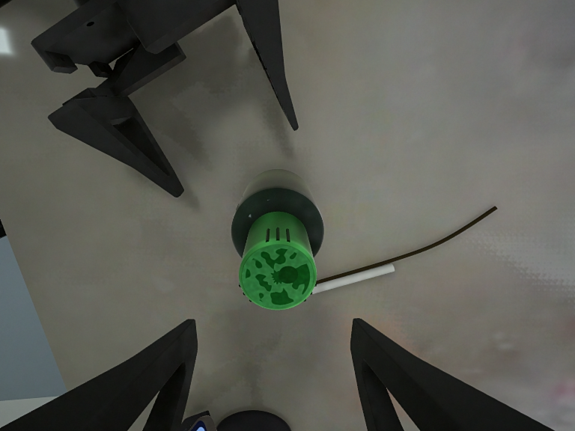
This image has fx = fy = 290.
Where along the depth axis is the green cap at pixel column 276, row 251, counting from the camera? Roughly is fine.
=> Approximately 0.13 m
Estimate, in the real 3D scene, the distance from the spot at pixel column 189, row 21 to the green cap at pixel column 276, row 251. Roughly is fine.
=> Approximately 0.12 m
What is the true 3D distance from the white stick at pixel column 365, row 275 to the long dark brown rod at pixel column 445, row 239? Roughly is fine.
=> Approximately 0.08 m
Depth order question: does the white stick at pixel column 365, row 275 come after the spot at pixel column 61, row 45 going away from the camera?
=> Yes
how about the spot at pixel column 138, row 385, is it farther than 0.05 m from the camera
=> Yes
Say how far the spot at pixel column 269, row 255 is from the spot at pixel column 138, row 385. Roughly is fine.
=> Approximately 0.07 m
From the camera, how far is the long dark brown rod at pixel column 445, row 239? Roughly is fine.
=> Approximately 0.28 m
